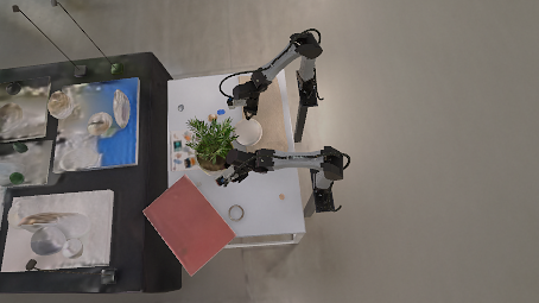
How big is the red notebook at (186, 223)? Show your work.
Real size ≈ 37.8 cm
Edges: (162, 193), (214, 256)
Size in the image = √((214 - 162)² + (256 - 193)²) = 82 px
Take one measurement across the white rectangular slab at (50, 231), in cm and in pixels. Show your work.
Real size ≈ 49.4 cm
Edges: (7, 234), (111, 227)
Size in the image = √((111 - 7)² + (234 - 227)²) = 104 px
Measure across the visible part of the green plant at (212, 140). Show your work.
Real size ≈ 23.8 cm
Edges: (212, 121), (212, 175)
Size in the image = 175 - 121 = 54 px
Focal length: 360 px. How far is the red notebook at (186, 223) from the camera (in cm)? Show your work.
Depth = focal length × real size / size in the image = 360 × 37.8 / 82 = 166.0 cm
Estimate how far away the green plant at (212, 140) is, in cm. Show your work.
Depth = focal length × real size / size in the image = 360 × 23.8 / 54 = 158.7 cm
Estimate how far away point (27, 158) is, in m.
1.87
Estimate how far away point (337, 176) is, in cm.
124.5
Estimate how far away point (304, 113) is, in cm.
207.9
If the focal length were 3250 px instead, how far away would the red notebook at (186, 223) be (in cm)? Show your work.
Depth = focal length × real size / size in the image = 3250 × 37.8 / 82 = 1498.2 cm
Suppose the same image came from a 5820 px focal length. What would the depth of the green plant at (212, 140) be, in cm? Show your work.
Depth = focal length × real size / size in the image = 5820 × 23.8 / 54 = 2565.1 cm
